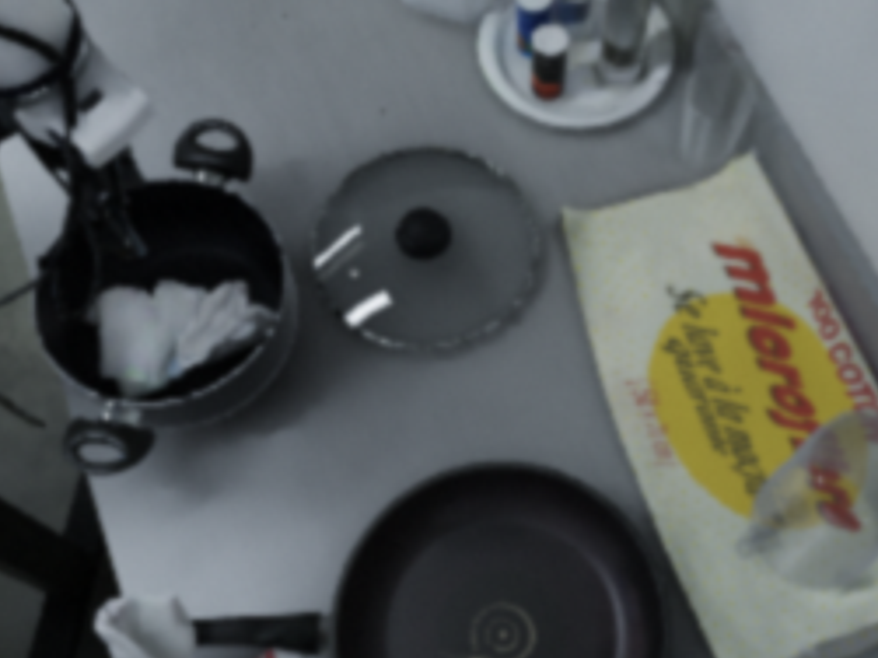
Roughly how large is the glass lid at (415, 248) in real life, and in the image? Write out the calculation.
Actual size ≈ 24.7 cm
Edges: (311, 248), (538, 248)
Size in the image = 538 − 311 = 227 px
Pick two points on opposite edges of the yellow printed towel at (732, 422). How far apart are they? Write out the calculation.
Actual size ≈ 26.8 cm
Edges: (629, 464), (866, 369)
Size in the image = √((866 − 629)² + (464 − 369)²) = 255 px
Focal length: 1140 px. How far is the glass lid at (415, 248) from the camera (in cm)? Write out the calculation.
Distance from the camera = focal length × actual size ÷ size in the image = 1140 × 24.7 ÷ 227 = 124.0 cm
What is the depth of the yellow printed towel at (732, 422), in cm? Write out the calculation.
Distance from the camera = focal length × actual size ÷ size in the image = 1140 × 26.8 ÷ 255 = 119.8 cm
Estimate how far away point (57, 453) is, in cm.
211.6
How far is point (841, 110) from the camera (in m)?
1.098
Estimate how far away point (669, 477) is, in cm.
115.5
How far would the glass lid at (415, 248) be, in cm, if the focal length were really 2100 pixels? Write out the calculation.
Distance from the camera = focal length × actual size ÷ size in the image = 2100 × 24.7 ÷ 227 = 228.5 cm
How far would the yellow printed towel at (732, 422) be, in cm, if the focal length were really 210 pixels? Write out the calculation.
Distance from the camera = focal length × actual size ÷ size in the image = 210 × 26.8 ÷ 255 = 22.1 cm
